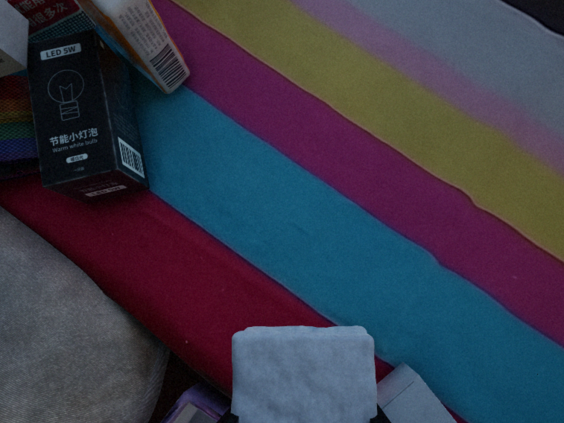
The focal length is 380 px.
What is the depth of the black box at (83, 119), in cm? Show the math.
Actual size ≈ 9.2 cm
Edge pixels: (68, 34), (98, 201)
Size in the image = sqrt((98 - 68)^2 + (201 - 34)^2) = 170 px
Distance from the camera = focal length * actual size / size in the image = 380 * 9.2 / 170 = 20.6 cm
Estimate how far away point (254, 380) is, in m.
0.122
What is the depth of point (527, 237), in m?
0.228
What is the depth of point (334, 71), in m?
0.245
